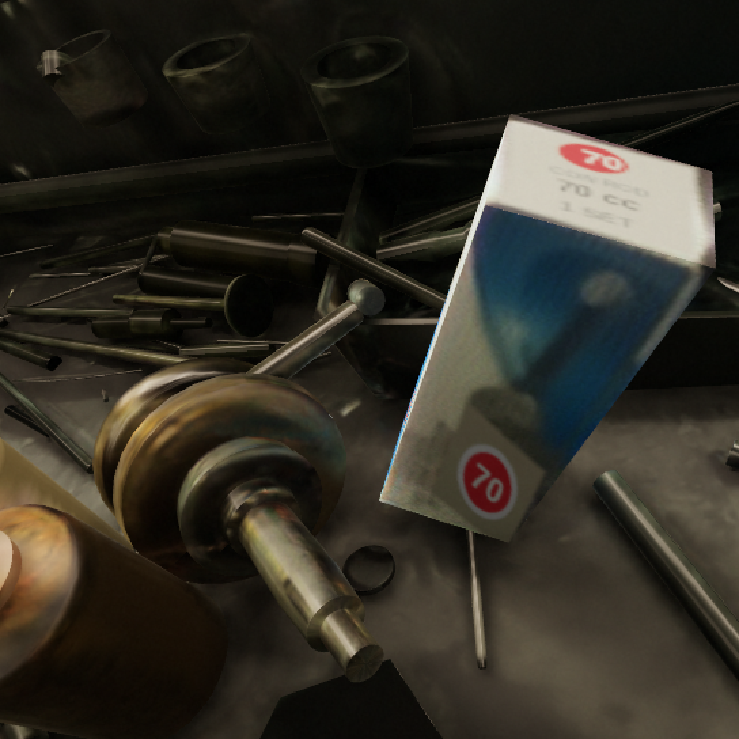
Q1. Would the dark hollow cylinder at (371, 101) make it through a 37 millimetres-wide passage?
A1. no

Q2. Between the crankshaft at (200, 465) and the dark hollow cylinder at (371, 101), how far is it (mm)?
A2. 203

Q3. distance from camera to the dark hollow cylinder at (371, 101) (mm)?
A3. 296

